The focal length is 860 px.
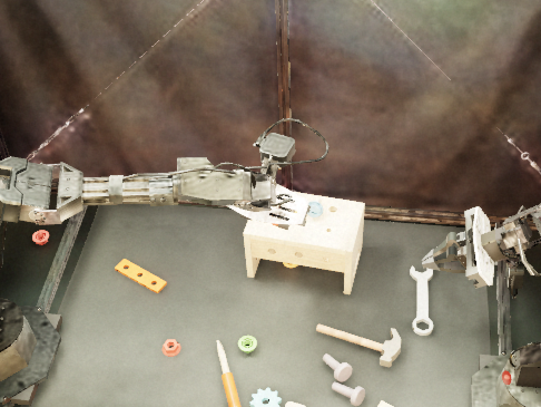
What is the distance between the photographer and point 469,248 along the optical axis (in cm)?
144.2

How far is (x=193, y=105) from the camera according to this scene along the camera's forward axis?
65.21 inches

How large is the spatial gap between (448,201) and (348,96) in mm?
327

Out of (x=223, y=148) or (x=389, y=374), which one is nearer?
(x=389, y=374)

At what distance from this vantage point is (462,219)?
1.746 m

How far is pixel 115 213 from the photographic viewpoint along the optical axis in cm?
181.8

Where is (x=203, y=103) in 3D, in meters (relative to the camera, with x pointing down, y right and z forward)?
(-0.190, -0.128, 1.649)

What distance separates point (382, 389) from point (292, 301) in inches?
9.85

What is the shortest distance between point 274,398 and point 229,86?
574 millimetres

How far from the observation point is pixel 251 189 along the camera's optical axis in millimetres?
1300

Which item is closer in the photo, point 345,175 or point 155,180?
point 155,180

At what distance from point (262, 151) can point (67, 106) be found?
1.636 feet

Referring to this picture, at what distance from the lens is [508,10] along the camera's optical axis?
4.645 feet

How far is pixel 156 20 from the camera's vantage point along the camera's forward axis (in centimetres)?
152.8

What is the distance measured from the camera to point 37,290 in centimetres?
168.2

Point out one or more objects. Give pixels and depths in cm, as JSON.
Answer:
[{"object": "grey wrench", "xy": [424, 301], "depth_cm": 161.7}]

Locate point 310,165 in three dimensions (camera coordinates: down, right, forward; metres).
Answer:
(-0.076, 0.079, 1.727)

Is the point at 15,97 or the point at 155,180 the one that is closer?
the point at 155,180
